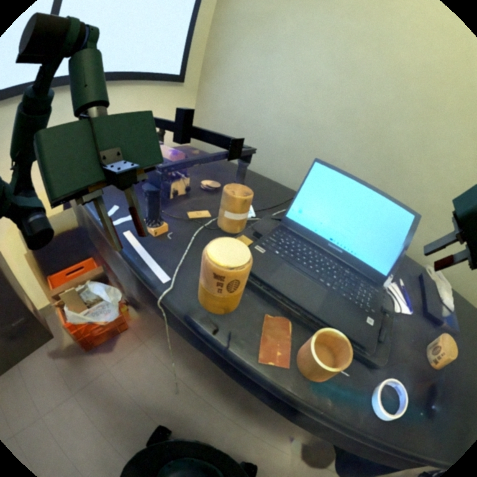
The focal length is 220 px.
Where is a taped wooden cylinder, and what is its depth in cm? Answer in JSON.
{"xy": [241, 197], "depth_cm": 54.5}
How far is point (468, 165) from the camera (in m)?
0.457
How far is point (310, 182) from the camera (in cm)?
61.3
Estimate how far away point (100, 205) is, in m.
0.201
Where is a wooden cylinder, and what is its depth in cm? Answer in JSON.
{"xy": [322, 356], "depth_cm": 34.9}
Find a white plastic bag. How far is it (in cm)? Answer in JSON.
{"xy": [74, 313], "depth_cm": 70.4}
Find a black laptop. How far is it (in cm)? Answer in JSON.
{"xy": [325, 227], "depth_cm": 58.5}
